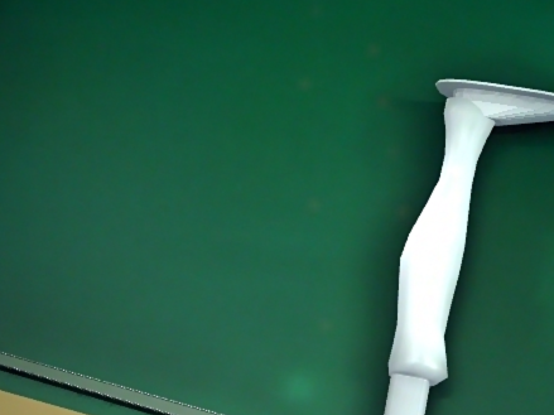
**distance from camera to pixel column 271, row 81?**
1.83 m

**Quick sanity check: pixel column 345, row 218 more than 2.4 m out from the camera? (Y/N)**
N

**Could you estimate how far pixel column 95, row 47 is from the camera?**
1.85 m

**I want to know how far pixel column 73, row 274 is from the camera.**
1.78 m

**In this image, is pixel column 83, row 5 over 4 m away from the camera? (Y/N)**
N

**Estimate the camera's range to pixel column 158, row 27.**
1.85 m

